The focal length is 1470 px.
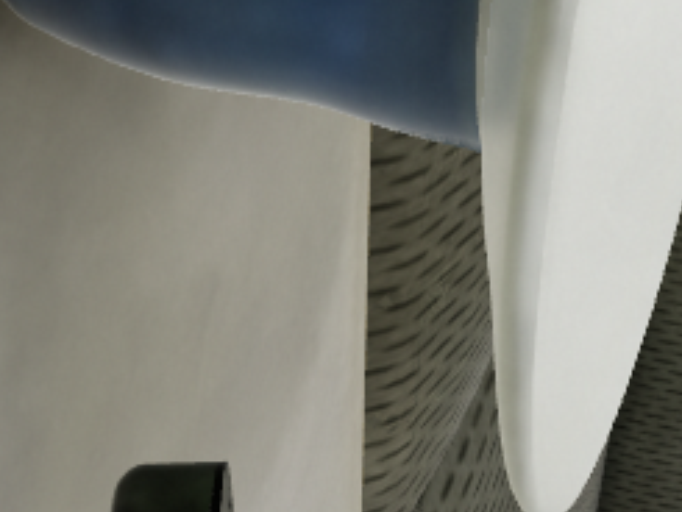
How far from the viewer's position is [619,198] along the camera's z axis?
207 millimetres

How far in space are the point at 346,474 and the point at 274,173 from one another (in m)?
0.125

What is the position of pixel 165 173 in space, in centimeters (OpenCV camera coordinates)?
(-3.0, -1.4, 24.7)

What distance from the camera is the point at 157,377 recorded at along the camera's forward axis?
26.2cm

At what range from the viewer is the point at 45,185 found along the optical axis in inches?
8.27

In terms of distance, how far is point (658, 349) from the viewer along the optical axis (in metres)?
1.079

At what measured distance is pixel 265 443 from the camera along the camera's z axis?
0.326 meters

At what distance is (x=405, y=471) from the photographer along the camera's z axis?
56.0 centimetres

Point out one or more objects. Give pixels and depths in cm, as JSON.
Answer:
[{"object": "white plate", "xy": [580, 54], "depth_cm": 17.2}]

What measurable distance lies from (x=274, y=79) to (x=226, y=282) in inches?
4.55

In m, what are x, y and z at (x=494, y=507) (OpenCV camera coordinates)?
(0.072, 0.118, 0.697)

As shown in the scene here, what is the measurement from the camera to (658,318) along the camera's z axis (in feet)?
3.492

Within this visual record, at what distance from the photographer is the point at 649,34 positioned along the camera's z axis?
0.212 meters
